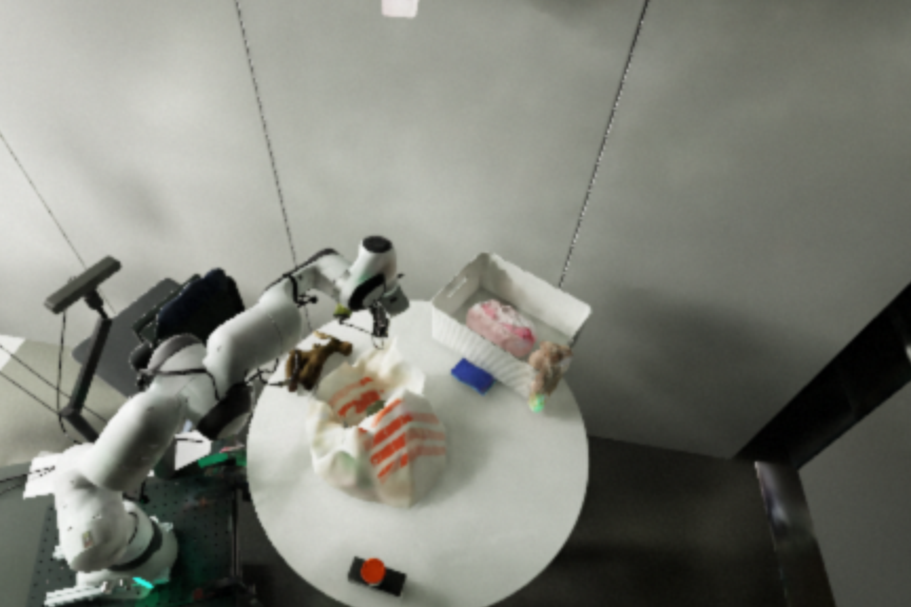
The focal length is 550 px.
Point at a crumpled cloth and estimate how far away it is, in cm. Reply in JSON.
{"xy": [549, 359], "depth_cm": 142.9}
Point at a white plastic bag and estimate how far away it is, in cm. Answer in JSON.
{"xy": [395, 439], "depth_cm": 136.2}
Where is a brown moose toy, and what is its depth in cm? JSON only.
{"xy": [315, 361], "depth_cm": 156.0}
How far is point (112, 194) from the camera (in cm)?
202.7
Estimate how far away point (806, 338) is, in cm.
189.6
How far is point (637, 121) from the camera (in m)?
1.43
